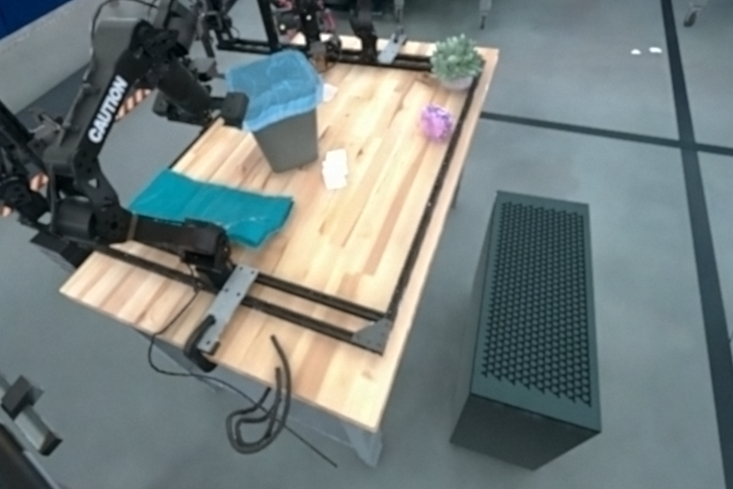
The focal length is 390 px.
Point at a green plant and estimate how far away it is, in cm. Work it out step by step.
Pixel: (452, 66)
Edge pixels: (433, 71), (483, 54)
Apparent size = sqrt((483 - 433)**2 + (71 - 54)**2) = 53 px
Physical size ~ 14.6 cm
Distance from the camera = focal length * physical size / apparent size = 390 * 14.6 / 53 = 107.4 cm
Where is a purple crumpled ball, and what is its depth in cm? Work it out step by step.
Pixel: (439, 120)
Edge pixels: (423, 108), (446, 134)
Apparent size = sqrt((446 - 423)**2 + (134 - 108)**2) = 35 px
Physical size ~ 9.2 cm
Distance from the camera = focal length * physical size / apparent size = 390 * 9.2 / 35 = 102.5 cm
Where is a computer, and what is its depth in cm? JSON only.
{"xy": [511, 401], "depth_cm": 81.7}
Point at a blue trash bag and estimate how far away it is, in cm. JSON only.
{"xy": [278, 92], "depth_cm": 86.7}
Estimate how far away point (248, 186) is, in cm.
104.4
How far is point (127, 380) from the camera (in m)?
1.52
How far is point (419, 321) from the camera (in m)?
1.53
